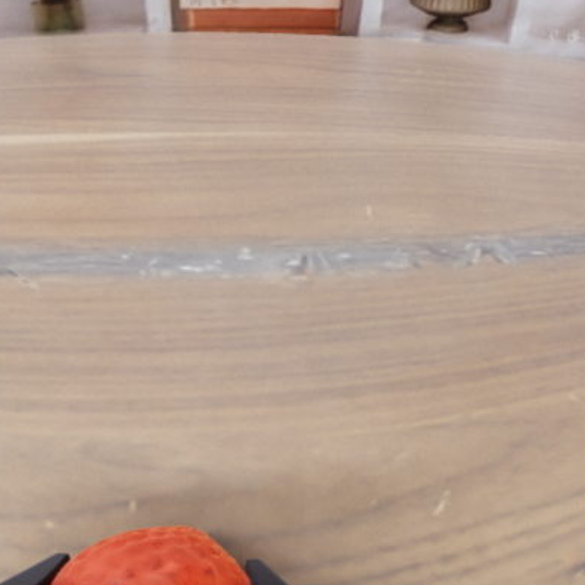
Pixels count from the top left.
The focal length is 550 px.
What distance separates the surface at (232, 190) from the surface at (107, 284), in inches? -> about 3.0 inches
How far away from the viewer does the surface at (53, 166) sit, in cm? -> about 23.7 centimetres
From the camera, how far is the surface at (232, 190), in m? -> about 0.239 metres
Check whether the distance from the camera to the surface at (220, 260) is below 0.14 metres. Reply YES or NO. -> NO
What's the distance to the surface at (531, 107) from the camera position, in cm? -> about 35.2 centimetres
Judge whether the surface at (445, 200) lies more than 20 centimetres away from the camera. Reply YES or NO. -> YES
